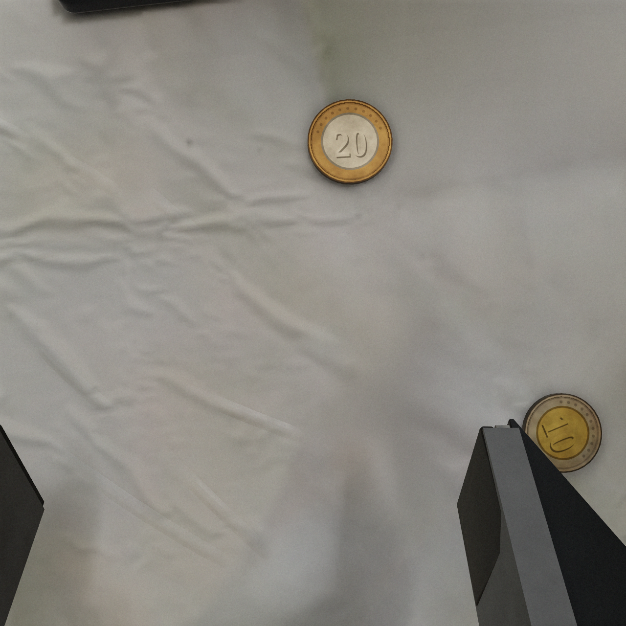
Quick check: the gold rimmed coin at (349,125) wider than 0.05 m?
no
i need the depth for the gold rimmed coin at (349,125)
0.217 m
